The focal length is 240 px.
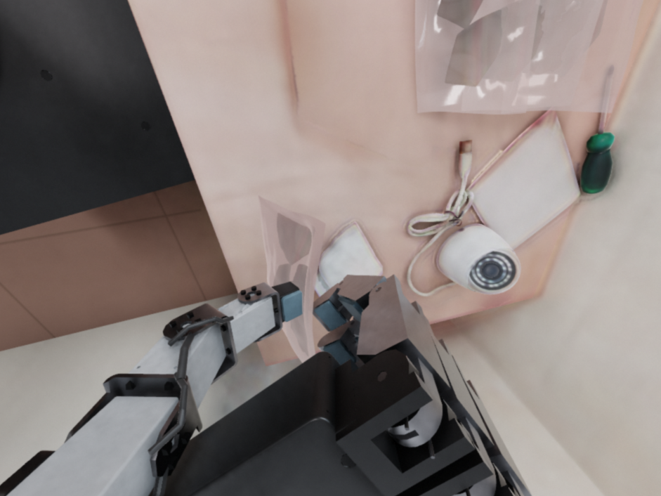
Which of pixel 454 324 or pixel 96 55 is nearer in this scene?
pixel 96 55

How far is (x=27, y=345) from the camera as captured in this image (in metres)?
0.94

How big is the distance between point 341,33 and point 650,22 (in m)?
0.37

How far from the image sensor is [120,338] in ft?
2.96

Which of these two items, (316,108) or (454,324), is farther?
(454,324)

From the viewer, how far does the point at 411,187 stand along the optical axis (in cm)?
30.2

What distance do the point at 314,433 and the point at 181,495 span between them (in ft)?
0.19

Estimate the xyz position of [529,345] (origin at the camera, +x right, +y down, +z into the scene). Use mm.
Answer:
(424, 206, 526)

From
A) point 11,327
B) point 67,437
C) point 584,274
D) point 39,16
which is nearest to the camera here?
point 67,437

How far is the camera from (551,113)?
28.8 centimetres

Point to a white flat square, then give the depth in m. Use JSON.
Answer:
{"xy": [534, 179], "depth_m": 0.331}

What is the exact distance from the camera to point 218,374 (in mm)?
152

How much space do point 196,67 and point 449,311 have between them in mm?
495

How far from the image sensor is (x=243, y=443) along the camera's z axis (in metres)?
0.09

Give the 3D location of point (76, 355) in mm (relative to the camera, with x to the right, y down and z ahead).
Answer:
(-927, 389, 862)

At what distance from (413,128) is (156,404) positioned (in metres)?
0.31

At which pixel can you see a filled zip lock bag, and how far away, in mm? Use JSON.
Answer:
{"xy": [279, 228], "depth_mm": 198}

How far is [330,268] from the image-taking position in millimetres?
293

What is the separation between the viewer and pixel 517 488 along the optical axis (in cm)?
9.4
